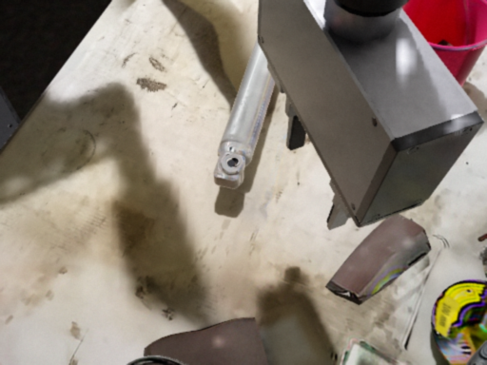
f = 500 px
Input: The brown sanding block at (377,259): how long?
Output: That's around 10.9 cm.
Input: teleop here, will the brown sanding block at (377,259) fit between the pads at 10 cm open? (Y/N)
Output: Y.
